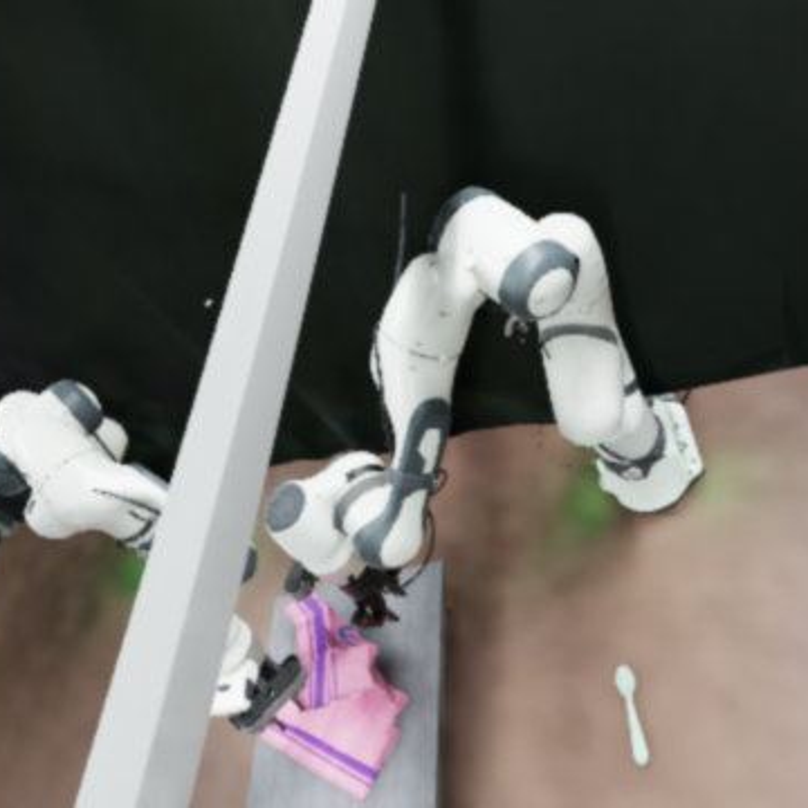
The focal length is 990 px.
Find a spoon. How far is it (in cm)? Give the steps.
Pixel: (627, 683)
Edge pixels: (621, 666), (645, 762)
Size in the image = √((645 − 621)² + (762 − 666)²) = 99 px
Physical size ≈ 15.5 cm
Depth = focal length × physical size ÷ size in the image = 990 × 15.5 ÷ 99 = 155.0 cm
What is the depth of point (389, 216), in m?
1.593
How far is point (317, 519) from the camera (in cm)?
133.5
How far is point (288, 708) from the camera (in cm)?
174.2
